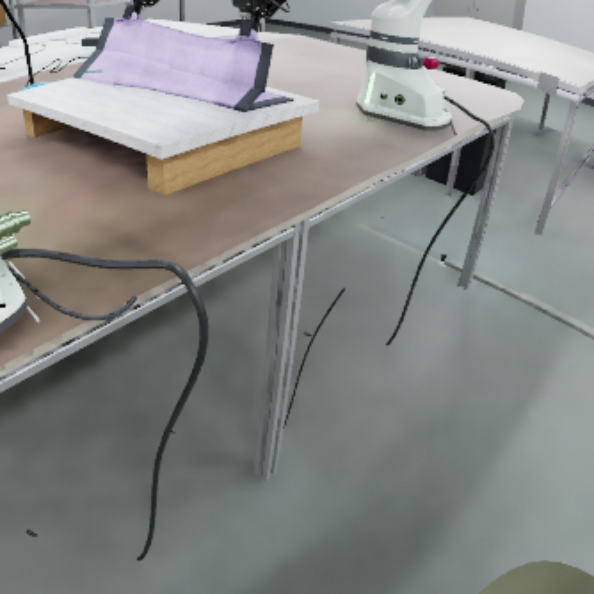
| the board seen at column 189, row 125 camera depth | 80 centimeters |
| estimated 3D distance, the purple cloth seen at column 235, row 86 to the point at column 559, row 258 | 192 centimeters |
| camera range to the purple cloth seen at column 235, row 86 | 89 centimeters |
